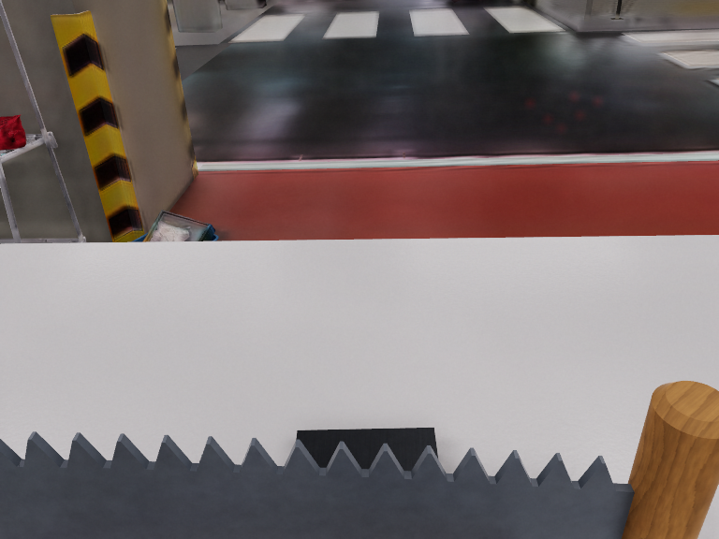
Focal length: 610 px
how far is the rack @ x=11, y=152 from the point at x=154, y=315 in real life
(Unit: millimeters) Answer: 1679
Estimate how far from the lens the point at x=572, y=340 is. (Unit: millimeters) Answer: 338
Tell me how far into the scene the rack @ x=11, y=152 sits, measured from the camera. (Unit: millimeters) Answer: 1756
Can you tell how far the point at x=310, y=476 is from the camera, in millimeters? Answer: 178
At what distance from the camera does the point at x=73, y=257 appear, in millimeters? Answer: 442
